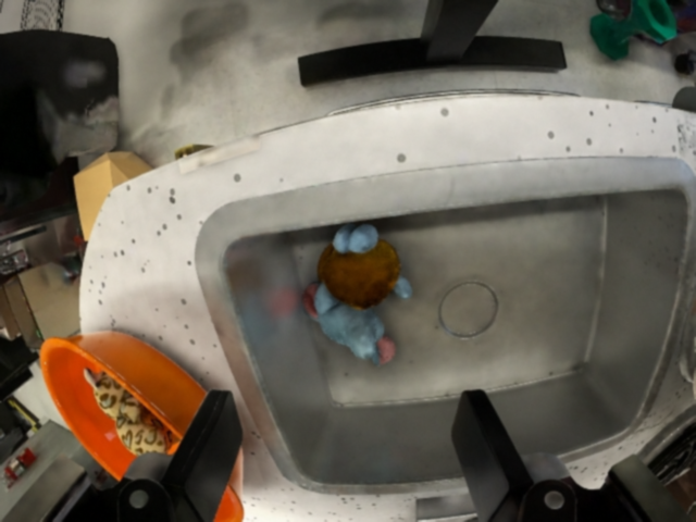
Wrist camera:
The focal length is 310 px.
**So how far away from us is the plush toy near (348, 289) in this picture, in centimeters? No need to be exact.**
15 centimetres

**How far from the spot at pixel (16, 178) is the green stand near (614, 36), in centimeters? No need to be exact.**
142 centimetres

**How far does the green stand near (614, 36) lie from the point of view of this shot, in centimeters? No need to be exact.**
40 centimetres

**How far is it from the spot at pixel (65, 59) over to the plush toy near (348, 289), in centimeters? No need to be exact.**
93 centimetres

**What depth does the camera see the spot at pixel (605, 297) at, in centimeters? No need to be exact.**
16 centimetres

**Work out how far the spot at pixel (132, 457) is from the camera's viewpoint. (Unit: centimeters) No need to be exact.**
17 centimetres

